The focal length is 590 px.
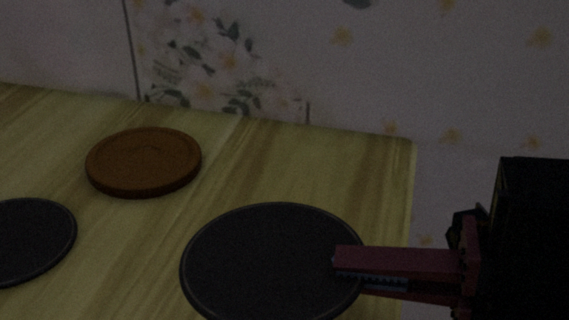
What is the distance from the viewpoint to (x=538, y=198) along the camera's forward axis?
10.90 inches

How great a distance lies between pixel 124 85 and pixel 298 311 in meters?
0.450

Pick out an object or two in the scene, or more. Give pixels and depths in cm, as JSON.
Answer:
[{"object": "brown round lid", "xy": [127, 177], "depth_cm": 54.9}]

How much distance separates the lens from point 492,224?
292mm

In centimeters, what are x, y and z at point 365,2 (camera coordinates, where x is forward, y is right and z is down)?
(56.9, 7.8, -15.1)

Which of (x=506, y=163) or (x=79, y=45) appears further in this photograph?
(x=79, y=45)

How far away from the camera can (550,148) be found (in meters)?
0.606

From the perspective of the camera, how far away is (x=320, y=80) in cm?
62.6

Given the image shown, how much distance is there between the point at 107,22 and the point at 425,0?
1.101ft

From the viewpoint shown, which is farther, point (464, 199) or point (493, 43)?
point (464, 199)

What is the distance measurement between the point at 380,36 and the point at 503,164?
310 millimetres

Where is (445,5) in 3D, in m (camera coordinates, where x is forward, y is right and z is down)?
(0.554, 0.151, -0.144)

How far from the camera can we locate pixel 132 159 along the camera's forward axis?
57.5 cm

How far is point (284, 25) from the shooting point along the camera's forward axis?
0.597 m

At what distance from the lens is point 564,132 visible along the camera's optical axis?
593 mm

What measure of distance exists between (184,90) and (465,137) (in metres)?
0.311

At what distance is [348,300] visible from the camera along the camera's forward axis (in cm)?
31.9

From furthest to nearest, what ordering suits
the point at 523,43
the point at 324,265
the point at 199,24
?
the point at 199,24 → the point at 523,43 → the point at 324,265
